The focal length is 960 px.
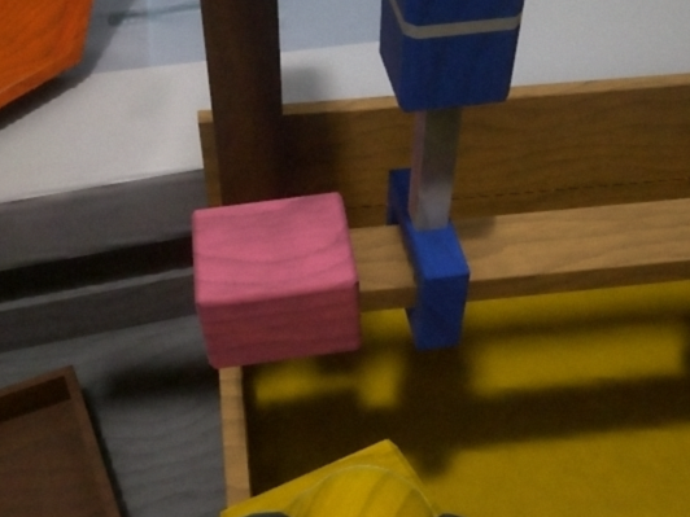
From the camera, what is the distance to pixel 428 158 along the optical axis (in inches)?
6.13

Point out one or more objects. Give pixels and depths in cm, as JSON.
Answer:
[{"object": "pink block", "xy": [274, 276], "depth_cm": 16.2}, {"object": "wooden bar", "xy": [519, 255], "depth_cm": 17.5}]

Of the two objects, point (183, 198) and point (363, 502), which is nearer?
point (363, 502)

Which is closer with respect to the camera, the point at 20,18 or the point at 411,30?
the point at 411,30

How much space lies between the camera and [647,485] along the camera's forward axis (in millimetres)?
246

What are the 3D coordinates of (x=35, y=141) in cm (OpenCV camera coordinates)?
(-8.5, -3.2, 26.0)

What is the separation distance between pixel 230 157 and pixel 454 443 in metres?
0.096

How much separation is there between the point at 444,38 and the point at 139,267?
0.172 meters

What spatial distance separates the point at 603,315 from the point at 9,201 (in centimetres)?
17.1

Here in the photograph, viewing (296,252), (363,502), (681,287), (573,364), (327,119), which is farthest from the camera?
(681,287)

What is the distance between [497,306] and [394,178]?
0.390ft

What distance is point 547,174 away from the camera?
264 mm

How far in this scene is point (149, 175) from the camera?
25.1 centimetres

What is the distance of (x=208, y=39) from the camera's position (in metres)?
0.201

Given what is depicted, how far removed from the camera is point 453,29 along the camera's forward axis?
0.131 m

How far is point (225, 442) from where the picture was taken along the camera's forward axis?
21.1 centimetres

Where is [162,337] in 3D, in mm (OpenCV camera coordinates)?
(-55, 24, 289)

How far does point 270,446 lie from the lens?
0.252 metres
